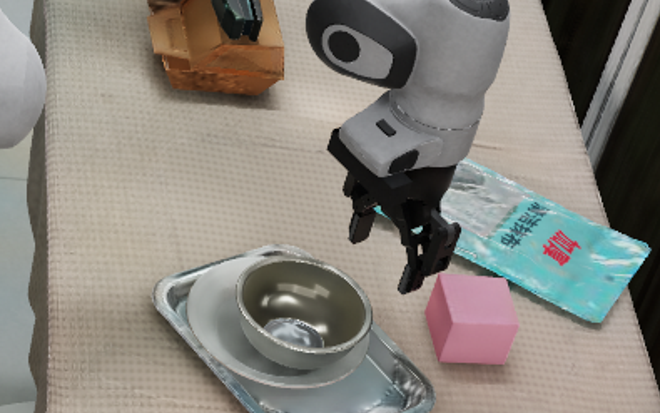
distance point column 550, row 243 and the small steel bowl @ column 293, row 310
Tell me briefly.
Looks like 0.32 metres.
In the actual world, point column 77, row 241 is how far from the pink cube @ column 462, row 333? Tell me briefly.
Roughly 0.40 metres.
Depth reading at the brown cardboard box @ column 199, row 37? Tell me briefly.
I'd estimate 2.49 metres.
Let me know the depth of the pink cube @ column 462, row 333. Tell me briefly.
That's 2.22 metres.
In terms of distance to the camera, which is greater: the small steel bowl @ column 293, row 310 or point column 634, row 285? Tell me briefly.
Point column 634, row 285 is further.
Checking: how far is the teal plastic package @ column 537, row 258 from my camera right now? Tell me briefly.
Looks like 2.37 metres.
From this vantage point, how far off is the dark stapler @ column 241, row 4? Tell me briefly.
It's roughly 2.47 metres from the lens.
